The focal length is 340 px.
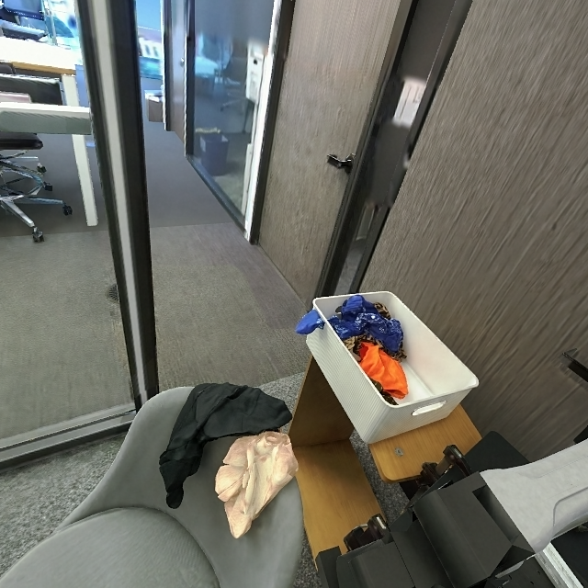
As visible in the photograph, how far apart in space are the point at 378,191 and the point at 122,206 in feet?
3.528

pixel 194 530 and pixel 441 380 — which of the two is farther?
pixel 441 380

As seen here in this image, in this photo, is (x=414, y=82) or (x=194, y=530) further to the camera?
(x=414, y=82)

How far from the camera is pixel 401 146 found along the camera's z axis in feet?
4.505

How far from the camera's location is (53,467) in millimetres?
1258

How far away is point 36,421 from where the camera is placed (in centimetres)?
137.6

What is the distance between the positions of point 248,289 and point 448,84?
1606 millimetres

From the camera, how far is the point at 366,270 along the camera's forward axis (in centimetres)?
152.1

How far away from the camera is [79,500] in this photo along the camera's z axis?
3.912 feet

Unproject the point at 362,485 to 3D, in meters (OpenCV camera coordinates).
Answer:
(0.275, 0.770, 1.373)

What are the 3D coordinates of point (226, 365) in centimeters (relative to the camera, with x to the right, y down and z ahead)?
(-35.0, 36.9, 176.9)

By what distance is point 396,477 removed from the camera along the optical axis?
762 mm

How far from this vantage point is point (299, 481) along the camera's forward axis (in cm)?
134.1

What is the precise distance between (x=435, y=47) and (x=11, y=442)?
2038mm

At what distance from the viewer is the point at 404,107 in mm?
1332

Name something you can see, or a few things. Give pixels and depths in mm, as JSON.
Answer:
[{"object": "black cloth", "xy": [221, 409], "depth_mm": 627}, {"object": "pale pink cloth", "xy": [265, 468], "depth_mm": 592}, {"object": "white plastic bin", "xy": [445, 383], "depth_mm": 918}, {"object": "leopard print cloth", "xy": [400, 356], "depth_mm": 1036}, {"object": "blue bandana", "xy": [354, 310], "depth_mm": 1018}]

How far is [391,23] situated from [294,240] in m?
1.232

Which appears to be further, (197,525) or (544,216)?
(544,216)
